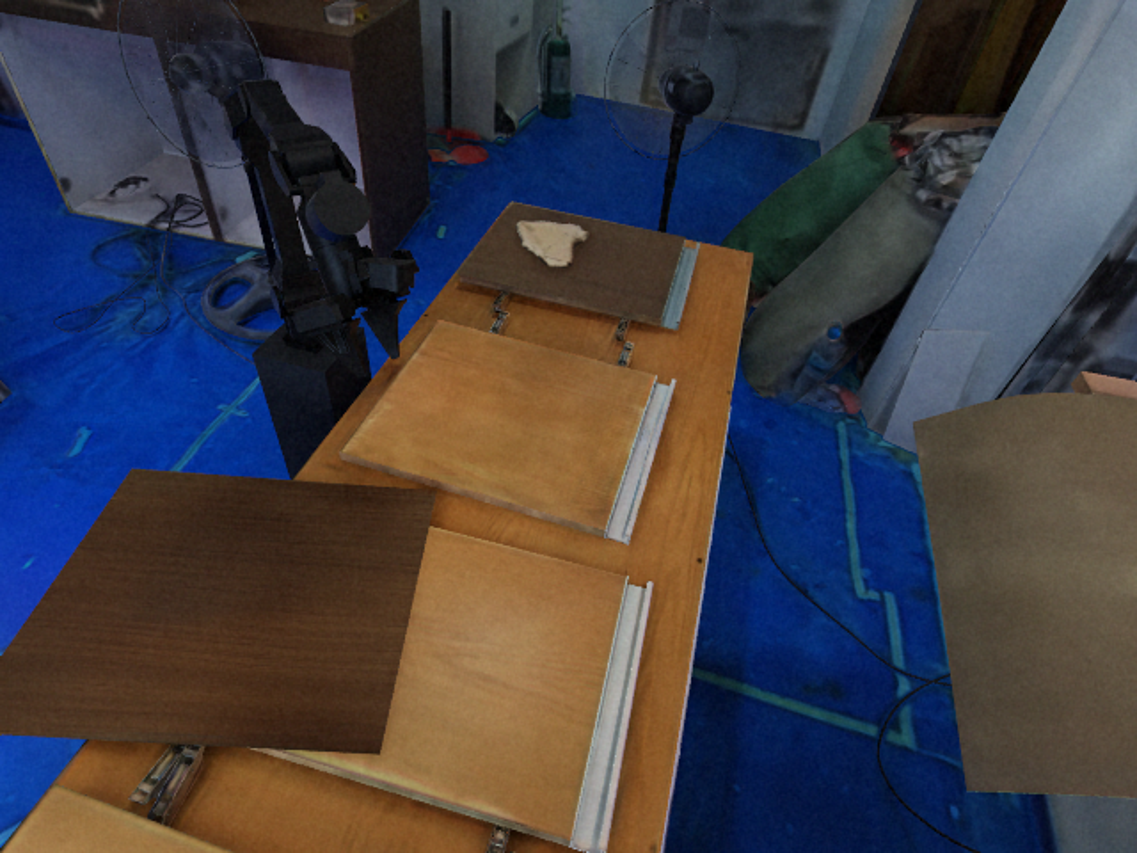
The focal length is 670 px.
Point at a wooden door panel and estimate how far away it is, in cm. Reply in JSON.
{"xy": [468, 736], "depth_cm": 71.6}
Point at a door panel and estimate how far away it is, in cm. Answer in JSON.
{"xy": [597, 278], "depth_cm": 139.3}
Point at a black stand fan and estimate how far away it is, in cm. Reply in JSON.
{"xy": [684, 59], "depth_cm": 214.4}
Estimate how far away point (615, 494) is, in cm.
98.5
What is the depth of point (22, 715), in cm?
68.8
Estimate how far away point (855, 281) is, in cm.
198.4
